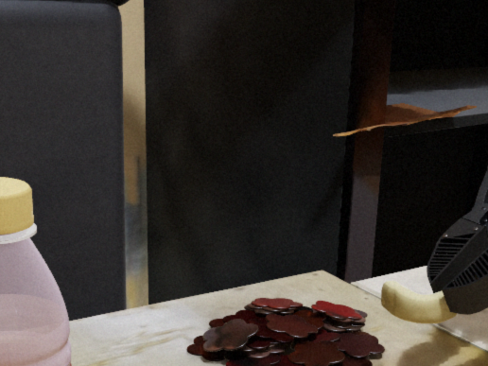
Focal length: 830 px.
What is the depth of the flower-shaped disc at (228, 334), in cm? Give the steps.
True size ≈ 4.2 cm
Endpoints: (202, 337), (257, 332)
Apparent size = sqrt((257 - 202)^2 + (337 - 332)^2) = 55 px
Depth = focal length * true size / apparent size = 830 * 4.2 / 55 = 63.4 cm
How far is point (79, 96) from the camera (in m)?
0.692
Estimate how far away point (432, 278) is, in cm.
56.1
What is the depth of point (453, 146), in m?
1.825
